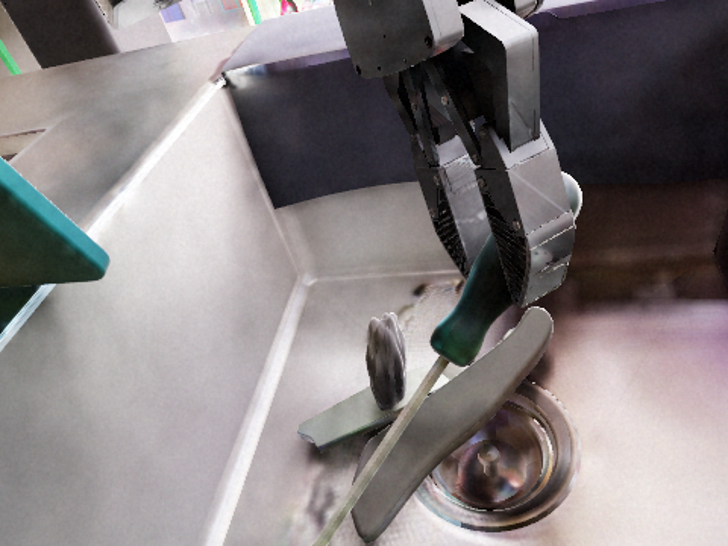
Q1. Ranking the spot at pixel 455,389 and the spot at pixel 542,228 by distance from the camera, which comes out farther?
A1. spot at pixel 455,389

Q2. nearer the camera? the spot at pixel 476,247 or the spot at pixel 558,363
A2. spot at pixel 476,247

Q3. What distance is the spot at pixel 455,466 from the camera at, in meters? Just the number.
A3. 0.374

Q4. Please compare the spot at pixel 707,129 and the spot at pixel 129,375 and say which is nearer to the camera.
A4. spot at pixel 129,375

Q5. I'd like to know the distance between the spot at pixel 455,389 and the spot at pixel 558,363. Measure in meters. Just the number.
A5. 0.080

